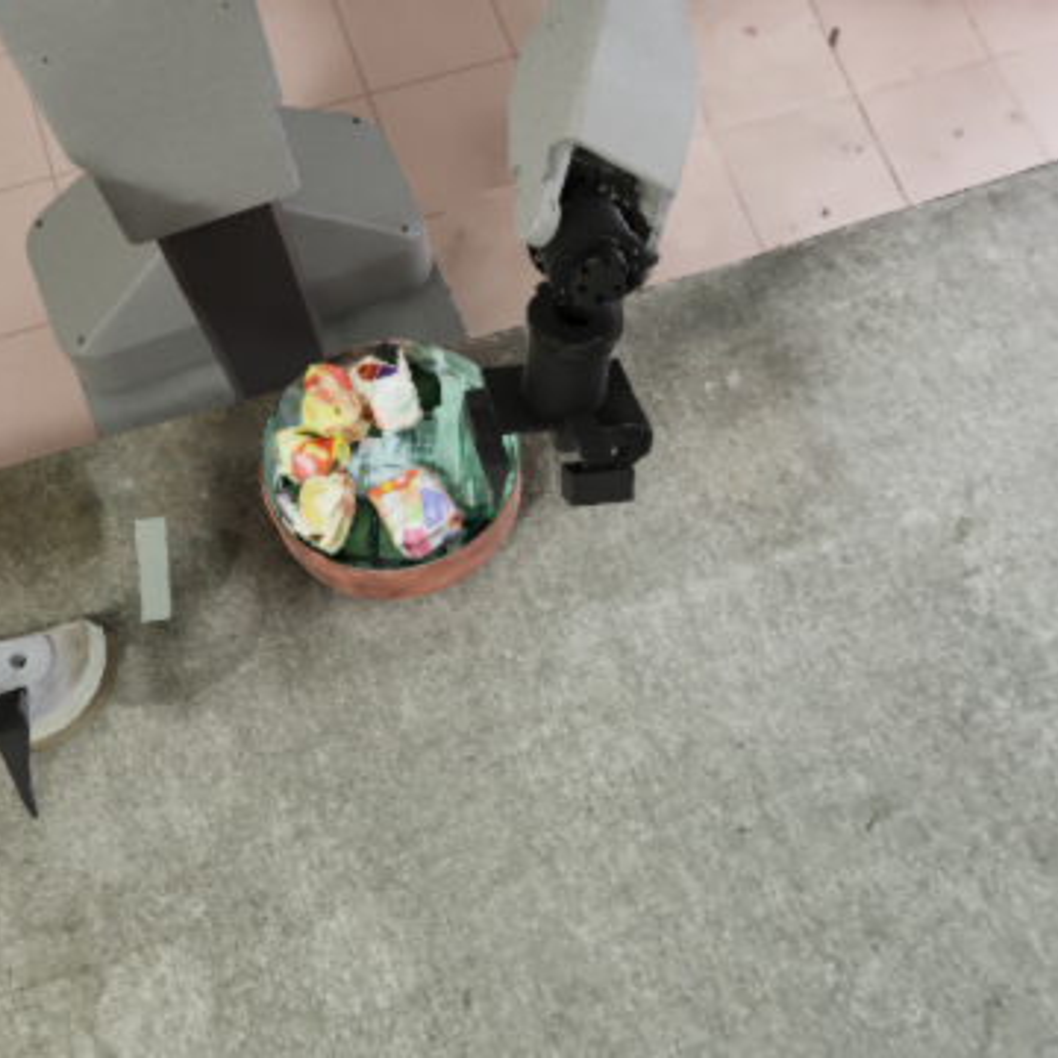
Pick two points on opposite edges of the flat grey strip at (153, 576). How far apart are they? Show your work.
Actual size ≈ 9.3 cm
Endpoints: (150, 520), (157, 619)
Size in pixels = sqrt((157 - 150)^2 + (619 - 520)^2) = 99 px
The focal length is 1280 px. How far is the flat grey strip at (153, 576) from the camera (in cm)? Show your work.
Depth = focal length * actual size / size in pixels = 1280 * 9.3 / 99 = 120.2 cm
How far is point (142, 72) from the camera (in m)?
1.001
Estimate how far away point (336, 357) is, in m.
1.157
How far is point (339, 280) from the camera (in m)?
1.673
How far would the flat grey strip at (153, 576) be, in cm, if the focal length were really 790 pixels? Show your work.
Depth = focal length * actual size / size in pixels = 790 * 9.3 / 99 = 74.2 cm
